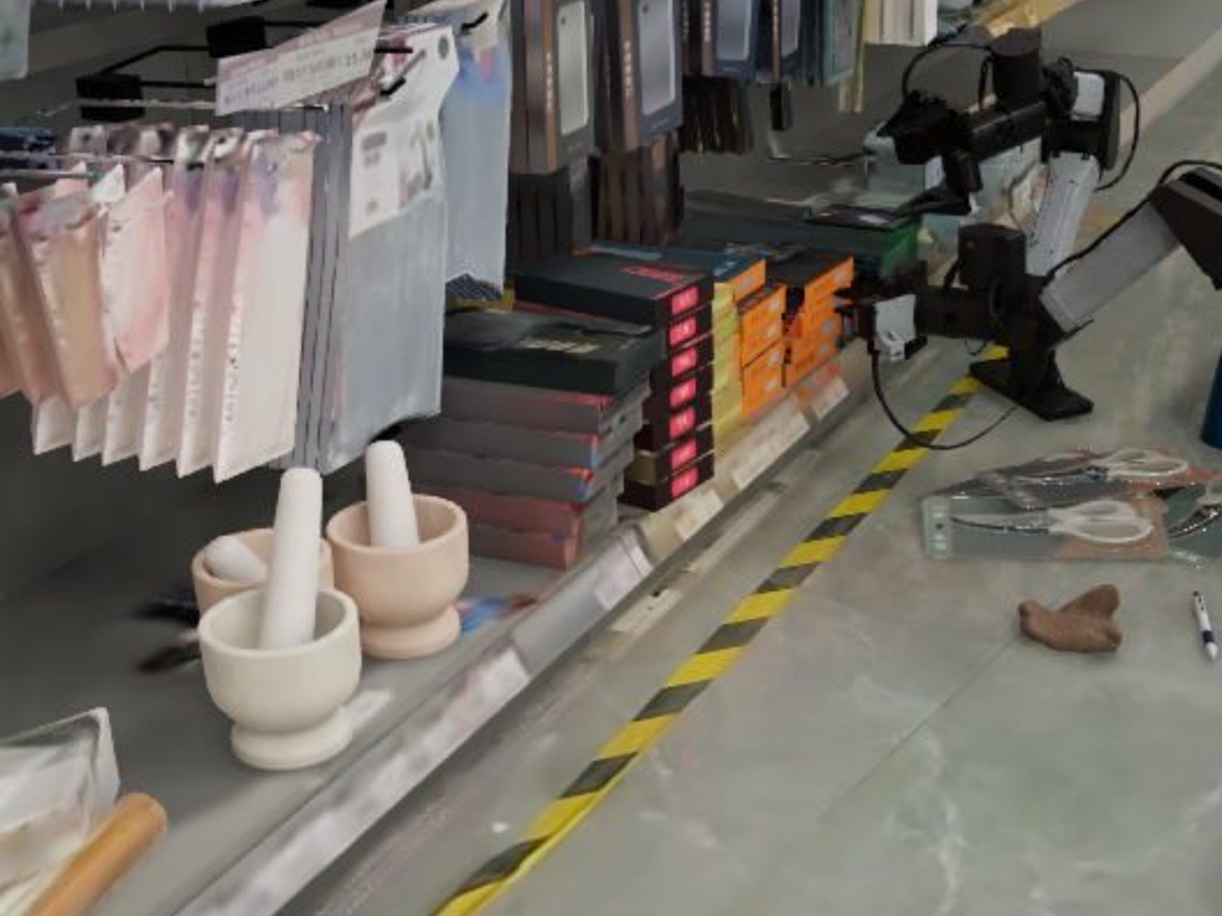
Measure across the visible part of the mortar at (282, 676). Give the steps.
True size: about 11.1 cm
Endpoints: (206, 683), (359, 671)
Size in pixels = sqrt((359 - 206)^2 + (683 - 671)^2) = 153 px
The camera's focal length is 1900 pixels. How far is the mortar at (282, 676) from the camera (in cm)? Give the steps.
Depth = focal length * true size / size in pixels = 1900 * 11.1 / 153 = 137.8 cm
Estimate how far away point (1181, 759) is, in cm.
165.4
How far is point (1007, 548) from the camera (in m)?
2.032
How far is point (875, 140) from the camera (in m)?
2.852
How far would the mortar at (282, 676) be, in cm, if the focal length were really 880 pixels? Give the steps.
Depth = focal length * true size / size in pixels = 880 * 11.1 / 153 = 63.8 cm
